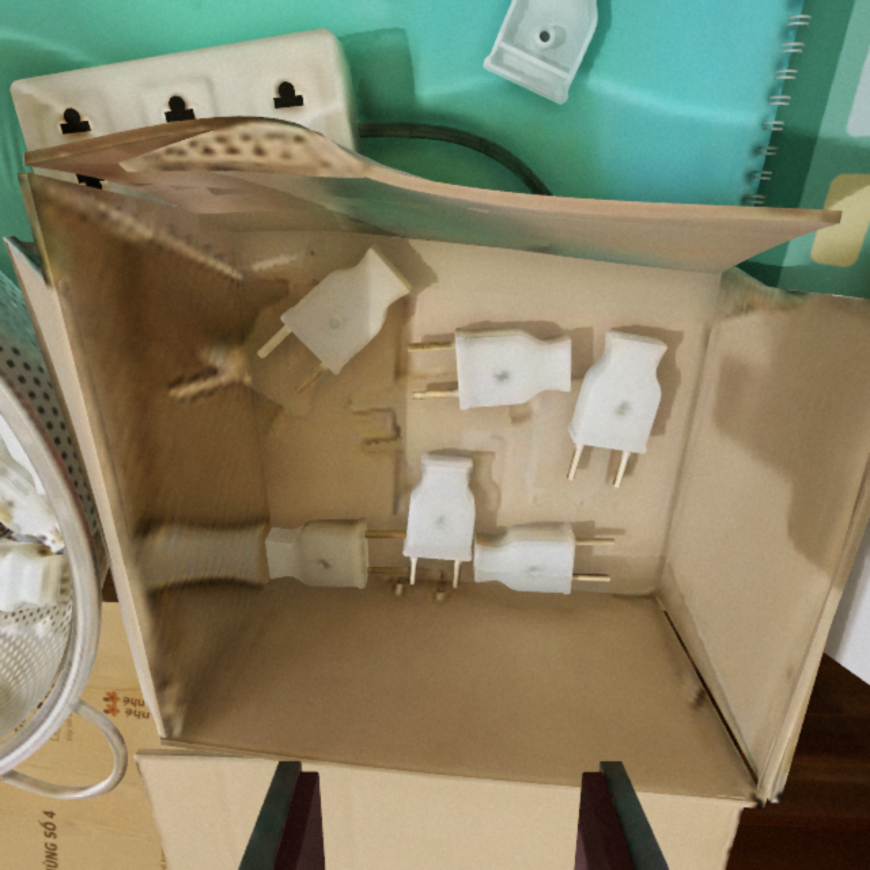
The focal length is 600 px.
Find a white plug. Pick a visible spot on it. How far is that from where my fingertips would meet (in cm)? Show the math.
Where the fingertips would meet: at (450, 825), depth ≈ 9.8 cm
White plug: at (443, 537), depth ≈ 25.0 cm
Forward = object depth − fingertip depth = 25.0 − 9.8 = 15.2 cm
Right of the fingertips ≈ 0.1 cm
Down from the fingertips ≈ -2.1 cm
Straight-line distance = √(forward² + right² + down²) = √(15.2² + 0.1² + (-2.1)²) = 15.3 cm
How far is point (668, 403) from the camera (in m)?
0.241
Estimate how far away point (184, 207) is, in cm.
18.5
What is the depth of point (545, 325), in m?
0.230
